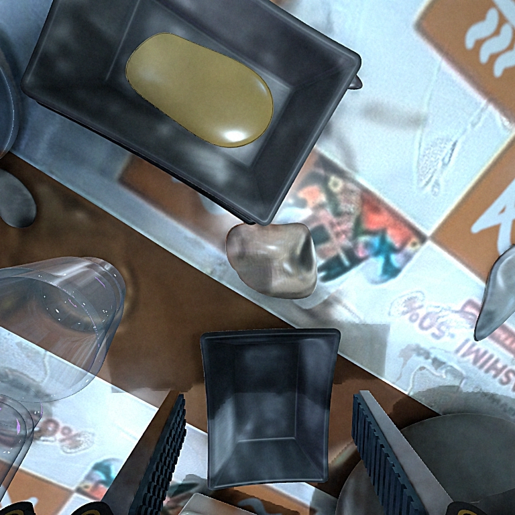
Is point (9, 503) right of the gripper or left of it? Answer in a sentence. To center on point (9, 503), the arm must translate left.
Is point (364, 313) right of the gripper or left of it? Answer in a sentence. To center on point (364, 313), the arm must translate right.
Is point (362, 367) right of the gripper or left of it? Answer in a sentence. To center on point (362, 367), the arm must translate right.
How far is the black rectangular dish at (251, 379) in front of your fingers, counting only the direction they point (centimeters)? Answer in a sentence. Moving straight along its axis, the tool tip reaches the level of the black rectangular dish at (251, 379) after 1.2 cm.
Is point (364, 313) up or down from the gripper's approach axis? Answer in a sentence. To aim directly at point (364, 313), the end effector must shift, in its own frame, up.
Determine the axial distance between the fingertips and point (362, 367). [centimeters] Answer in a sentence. The forward distance from the fingertips along the gripper's pointing direction to point (362, 367) is 2.6 cm.
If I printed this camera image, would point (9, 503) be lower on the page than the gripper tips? Yes.
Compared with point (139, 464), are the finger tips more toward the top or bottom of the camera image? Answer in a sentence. The finger tips are closer to the top edge than point (139, 464).
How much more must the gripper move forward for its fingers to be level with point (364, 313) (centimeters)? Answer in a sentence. The fingertips would come level with point (364, 313) after a forward move of 2.1 cm.
